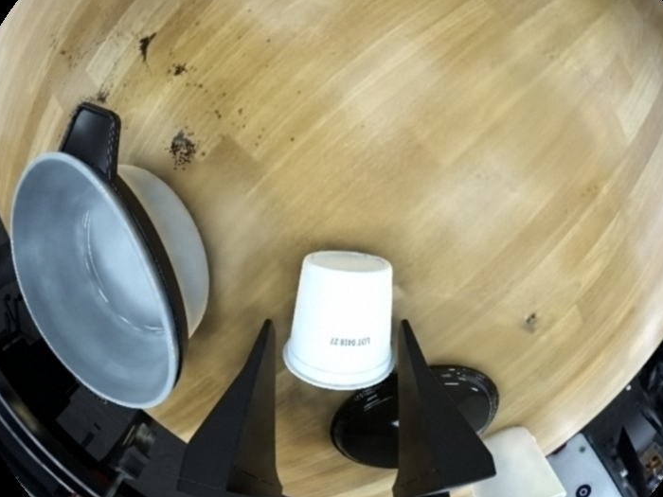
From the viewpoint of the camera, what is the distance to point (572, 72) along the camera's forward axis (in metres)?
0.091

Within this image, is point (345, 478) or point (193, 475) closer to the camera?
point (193, 475)

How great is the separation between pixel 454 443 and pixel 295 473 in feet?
0.650

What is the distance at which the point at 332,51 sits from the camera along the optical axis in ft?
0.332

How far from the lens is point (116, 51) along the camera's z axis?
0.323 ft

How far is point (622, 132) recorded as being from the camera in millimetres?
97

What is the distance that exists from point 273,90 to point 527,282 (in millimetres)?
166

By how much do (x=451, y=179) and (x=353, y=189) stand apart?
46 millimetres

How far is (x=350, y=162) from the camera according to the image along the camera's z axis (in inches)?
4.58

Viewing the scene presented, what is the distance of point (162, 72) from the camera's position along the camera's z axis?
104 mm

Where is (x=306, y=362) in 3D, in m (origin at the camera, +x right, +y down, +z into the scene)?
(-0.010, 0.044, 0.101)

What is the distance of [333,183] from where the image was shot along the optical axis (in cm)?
11.9

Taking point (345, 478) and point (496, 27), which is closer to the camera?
point (496, 27)

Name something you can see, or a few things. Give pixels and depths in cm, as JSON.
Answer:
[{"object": "pot", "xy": [121, 285], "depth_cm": 13.9}]

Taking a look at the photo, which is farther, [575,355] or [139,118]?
[575,355]

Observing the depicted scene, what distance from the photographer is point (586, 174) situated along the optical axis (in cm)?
10.9

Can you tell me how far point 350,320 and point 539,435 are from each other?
276 mm

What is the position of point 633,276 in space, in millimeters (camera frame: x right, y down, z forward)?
(241, 26, 126)
